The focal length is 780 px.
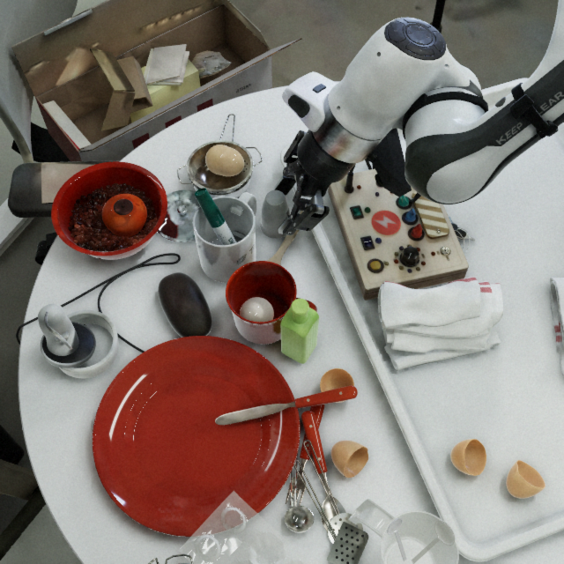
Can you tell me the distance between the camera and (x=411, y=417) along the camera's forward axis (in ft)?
3.249

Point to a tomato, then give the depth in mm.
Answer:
(129,206), 1090 mm

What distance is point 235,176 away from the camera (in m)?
1.183

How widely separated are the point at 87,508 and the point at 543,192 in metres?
0.785

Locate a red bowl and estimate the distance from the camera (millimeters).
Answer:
[65, 203], 1117 millimeters

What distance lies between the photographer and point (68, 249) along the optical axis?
1126mm

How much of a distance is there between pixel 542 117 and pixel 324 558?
0.552 metres

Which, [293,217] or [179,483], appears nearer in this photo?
[179,483]

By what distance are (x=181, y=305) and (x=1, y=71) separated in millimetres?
569

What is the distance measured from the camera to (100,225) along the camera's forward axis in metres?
1.112

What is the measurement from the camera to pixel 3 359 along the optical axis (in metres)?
1.838

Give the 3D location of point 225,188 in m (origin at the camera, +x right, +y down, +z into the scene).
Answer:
(-0.086, -0.142, 1.172)

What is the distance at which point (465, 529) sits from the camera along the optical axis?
3.023 ft

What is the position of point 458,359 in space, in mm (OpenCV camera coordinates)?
(235, 103, 1032)

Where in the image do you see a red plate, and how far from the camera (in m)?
[160, 478], 0.954 m

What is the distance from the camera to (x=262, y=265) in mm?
1025

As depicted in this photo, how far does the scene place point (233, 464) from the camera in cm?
96.1

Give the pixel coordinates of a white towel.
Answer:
[445,319]

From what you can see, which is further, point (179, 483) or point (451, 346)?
point (451, 346)

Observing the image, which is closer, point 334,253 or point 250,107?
point 334,253

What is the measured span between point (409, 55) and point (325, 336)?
1.291ft
